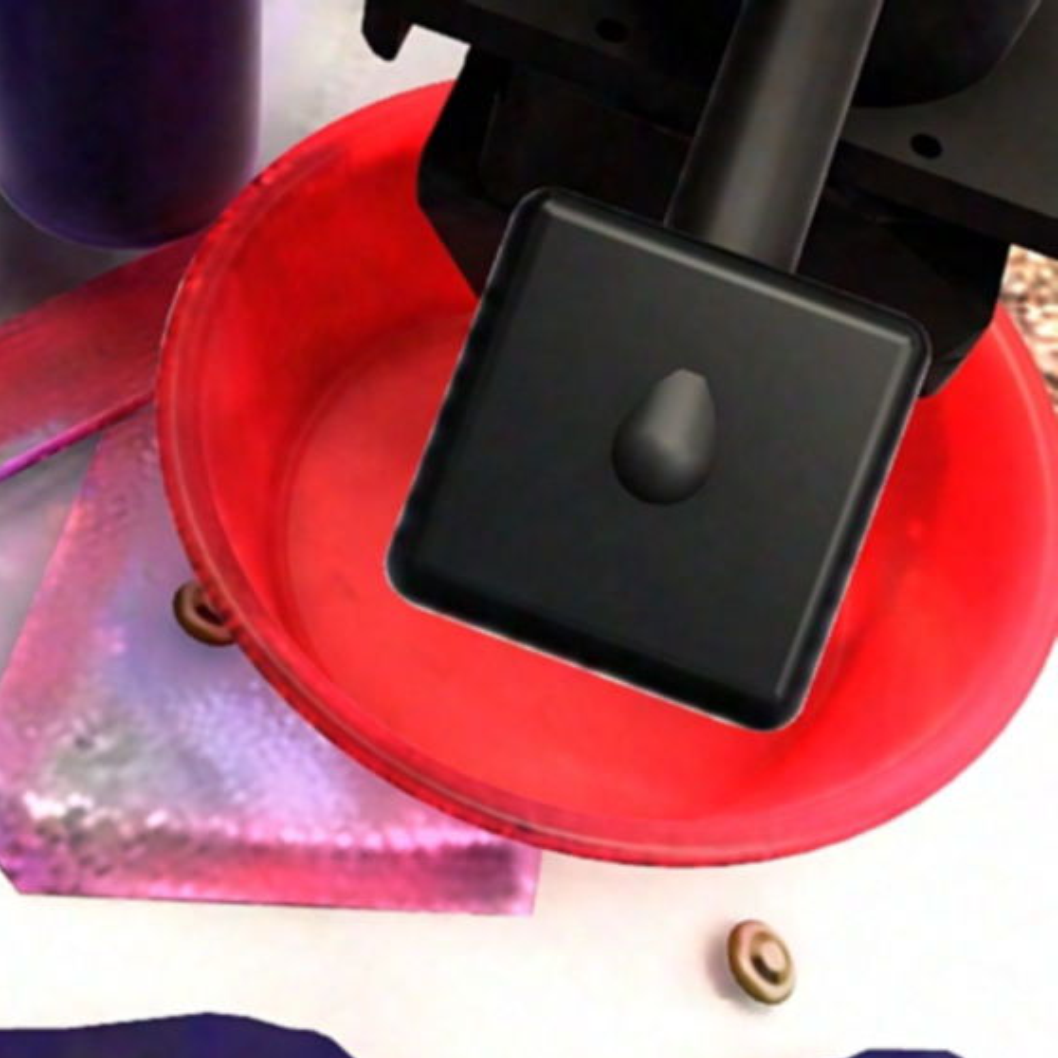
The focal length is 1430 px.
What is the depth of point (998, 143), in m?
0.173
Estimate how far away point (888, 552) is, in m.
0.280
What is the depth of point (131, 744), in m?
0.252
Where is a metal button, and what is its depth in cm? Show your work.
Location: (761, 948)
Endpoints: (740, 921), (781, 1002)
Size in the image = sqrt((781 - 740)**2 + (1002 - 921)**2) = 91 px
Real size ~ 1.5 cm
Distance = focal length * real size / size in the image = 1430 * 1.5 / 91 = 23.6 cm
